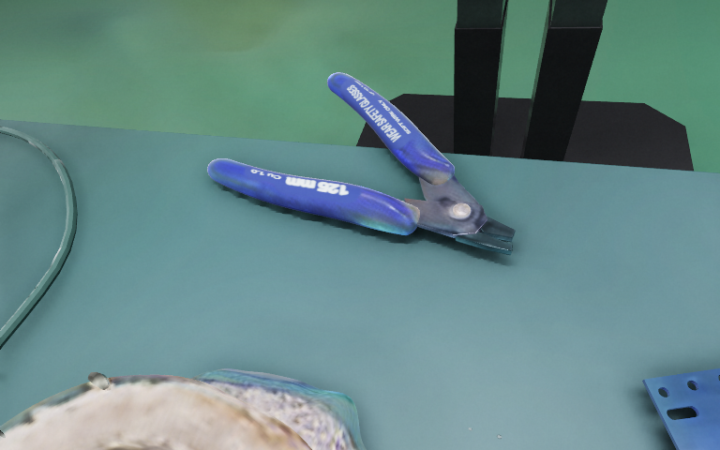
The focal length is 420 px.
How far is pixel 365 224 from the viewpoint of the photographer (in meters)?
0.161

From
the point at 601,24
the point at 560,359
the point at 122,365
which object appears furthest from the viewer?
the point at 601,24

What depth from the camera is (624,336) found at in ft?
0.422

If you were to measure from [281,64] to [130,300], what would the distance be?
5.189 ft

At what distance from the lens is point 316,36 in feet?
5.507

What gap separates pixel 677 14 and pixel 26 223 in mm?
1797

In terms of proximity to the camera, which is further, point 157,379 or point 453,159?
point 453,159

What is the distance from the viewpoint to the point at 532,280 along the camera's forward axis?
14.4 centimetres

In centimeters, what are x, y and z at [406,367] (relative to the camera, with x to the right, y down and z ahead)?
(1.5, 4.6, 13.4)

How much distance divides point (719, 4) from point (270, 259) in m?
1.837

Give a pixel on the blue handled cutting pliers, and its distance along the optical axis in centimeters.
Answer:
(436, 216), 15.6 centimeters

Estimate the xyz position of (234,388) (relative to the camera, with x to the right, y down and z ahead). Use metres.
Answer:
(-0.038, 0.050, 0.129)

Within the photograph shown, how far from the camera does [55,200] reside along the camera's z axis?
21.4 cm

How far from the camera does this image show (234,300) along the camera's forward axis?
0.160 metres

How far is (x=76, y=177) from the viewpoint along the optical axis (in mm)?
222

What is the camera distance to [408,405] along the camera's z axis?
12.7 cm

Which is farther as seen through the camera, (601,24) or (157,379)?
(601,24)

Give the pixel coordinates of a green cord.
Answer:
(7,333)

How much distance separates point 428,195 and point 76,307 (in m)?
0.150
